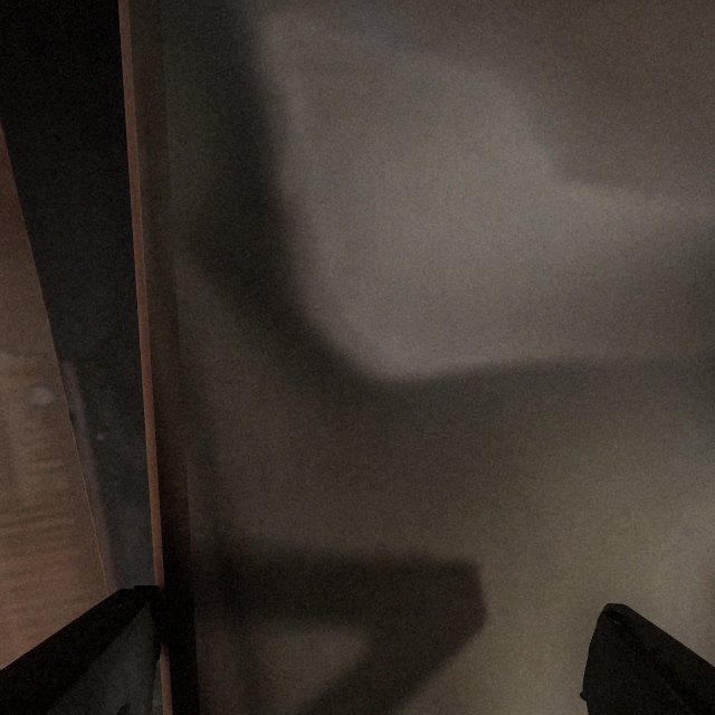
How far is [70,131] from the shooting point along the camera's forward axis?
158mm

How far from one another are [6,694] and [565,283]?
0.278ft

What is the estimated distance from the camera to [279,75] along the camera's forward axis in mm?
83

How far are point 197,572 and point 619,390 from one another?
6.8 cm

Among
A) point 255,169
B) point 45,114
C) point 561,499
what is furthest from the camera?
point 45,114

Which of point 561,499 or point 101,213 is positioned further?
point 101,213

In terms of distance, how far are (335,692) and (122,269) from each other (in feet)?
0.36

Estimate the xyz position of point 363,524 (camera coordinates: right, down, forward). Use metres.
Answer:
(0.001, 0.023, 0.095)

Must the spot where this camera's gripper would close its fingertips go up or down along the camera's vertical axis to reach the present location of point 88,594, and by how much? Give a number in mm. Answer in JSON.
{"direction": "down", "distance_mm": 24}

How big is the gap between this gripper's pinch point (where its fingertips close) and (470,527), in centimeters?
2.1

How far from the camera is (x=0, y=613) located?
0.583 feet

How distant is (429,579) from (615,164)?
0.217 feet

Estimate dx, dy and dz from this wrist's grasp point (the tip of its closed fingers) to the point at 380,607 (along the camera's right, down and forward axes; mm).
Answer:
(1, -2, 4)

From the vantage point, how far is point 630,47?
0.333 feet

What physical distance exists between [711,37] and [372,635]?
0.10 metres

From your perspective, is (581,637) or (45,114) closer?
(581,637)

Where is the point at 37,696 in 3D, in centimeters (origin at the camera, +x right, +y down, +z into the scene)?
(-2.9, 3.1, 6.4)

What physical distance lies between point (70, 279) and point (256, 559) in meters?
0.10

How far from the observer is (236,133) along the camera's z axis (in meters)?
0.08

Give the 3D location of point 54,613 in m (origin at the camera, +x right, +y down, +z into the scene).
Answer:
(-0.078, 0.066, 0.181)

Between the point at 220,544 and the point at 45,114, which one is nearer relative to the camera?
the point at 220,544

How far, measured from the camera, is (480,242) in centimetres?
9.6

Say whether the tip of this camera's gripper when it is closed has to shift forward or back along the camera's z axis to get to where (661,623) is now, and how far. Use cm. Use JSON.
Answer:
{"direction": "forward", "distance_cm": 2.6}

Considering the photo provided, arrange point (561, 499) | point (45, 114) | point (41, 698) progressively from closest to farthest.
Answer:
point (41, 698) → point (561, 499) → point (45, 114)

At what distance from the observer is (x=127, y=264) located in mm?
166

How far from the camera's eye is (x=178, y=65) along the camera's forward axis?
0.258 ft

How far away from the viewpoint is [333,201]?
3.45 inches
